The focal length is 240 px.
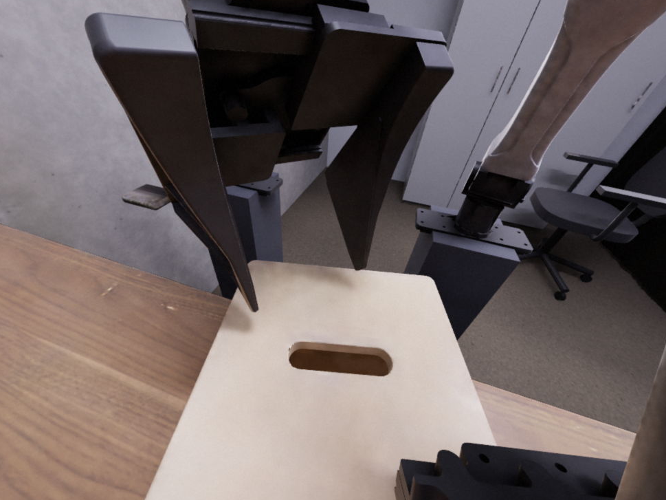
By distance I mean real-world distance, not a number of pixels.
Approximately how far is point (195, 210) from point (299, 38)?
7.2 centimetres

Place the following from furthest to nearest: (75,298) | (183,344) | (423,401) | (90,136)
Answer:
(90,136), (75,298), (183,344), (423,401)

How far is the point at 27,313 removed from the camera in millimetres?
257

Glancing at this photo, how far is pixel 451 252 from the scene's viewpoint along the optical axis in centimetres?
43.7

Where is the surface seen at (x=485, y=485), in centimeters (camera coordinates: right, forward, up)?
(3.3, 5.4, -5.1)

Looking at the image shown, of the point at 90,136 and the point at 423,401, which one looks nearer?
the point at 423,401

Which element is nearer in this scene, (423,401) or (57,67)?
(423,401)

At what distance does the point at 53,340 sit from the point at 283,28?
1.144ft

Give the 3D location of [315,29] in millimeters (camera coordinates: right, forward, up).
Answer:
(-6, 84, 76)

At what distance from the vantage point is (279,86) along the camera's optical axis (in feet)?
0.366

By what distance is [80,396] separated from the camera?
8.11 inches

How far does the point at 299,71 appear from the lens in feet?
0.336

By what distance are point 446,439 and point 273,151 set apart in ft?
0.552

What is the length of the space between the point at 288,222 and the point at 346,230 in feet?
5.964

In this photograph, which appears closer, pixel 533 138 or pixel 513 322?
pixel 533 138

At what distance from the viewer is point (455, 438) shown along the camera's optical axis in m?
0.117

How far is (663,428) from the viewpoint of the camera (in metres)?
0.031

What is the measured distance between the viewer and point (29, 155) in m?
0.559

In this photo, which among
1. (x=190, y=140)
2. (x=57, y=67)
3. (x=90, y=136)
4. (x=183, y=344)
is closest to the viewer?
(x=190, y=140)

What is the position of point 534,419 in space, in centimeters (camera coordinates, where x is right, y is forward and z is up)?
(18.5, 23.1, -15.5)

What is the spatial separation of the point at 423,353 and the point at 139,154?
1027mm

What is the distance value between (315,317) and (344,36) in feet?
0.460

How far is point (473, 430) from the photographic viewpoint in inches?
4.75
